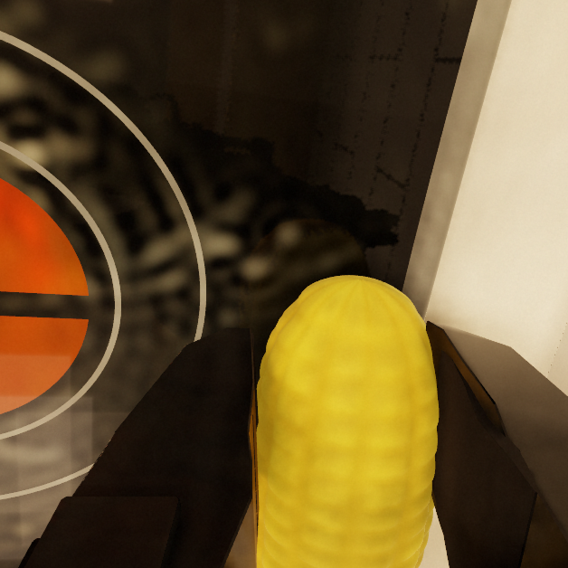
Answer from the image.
The spot at <265, 117> is how far from the camera?
A. 0.341 metres
B. 0.084 metres
C. 0.687 metres
D. 0.169 metres
B
Find the distance between the spot at <242, 364> and the camera.
A. 0.074 metres
B. 0.041 metres
A
How far is it from the spot at <296, 442> over to the spot at <265, 117>?
A. 0.210 metres
B. 0.051 metres
C. 0.426 metres
D. 0.104 metres
B
What's the distance from my viewpoint to the spot at <399, 23>?
A. 0.081 metres
B. 0.047 metres
A
how far is it the spot at <430, 141> to the spot at <399, 23>
A. 0.049 metres
B. 0.075 metres
C. 0.020 metres
D. 0.032 metres
C
Check which of the spot at <430, 141> and the spot at <101, 481> is farther from the camera.
A. the spot at <430, 141>
B. the spot at <101, 481>
A
